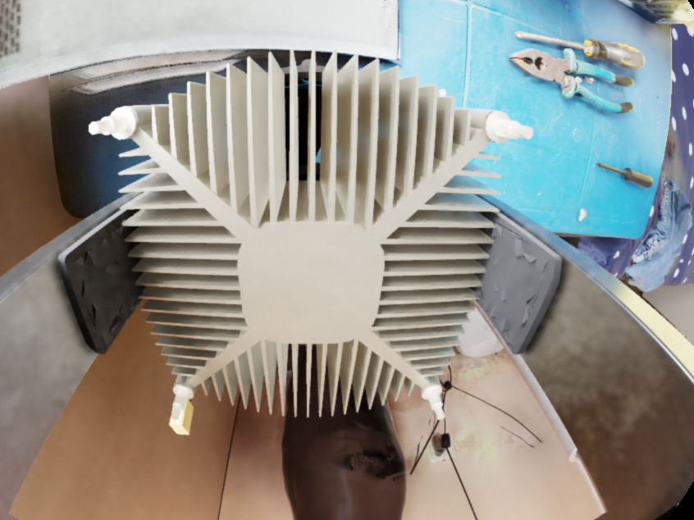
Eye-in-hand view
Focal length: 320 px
What vertical offset, in the gripper frame, lies between the teal pliers and the gripper's approach axis?
a. 9.2 cm up
b. 9.2 cm down
a
What's the along-axis gap between the gripper tips and the teal pliers?
a. 15.0 cm
b. 3.3 cm
c. 5.4 cm
d. 9.0 cm
a
The teal pliers sideways from the fingers: how far?
a. 22.3 cm left
b. 22.3 cm right
b
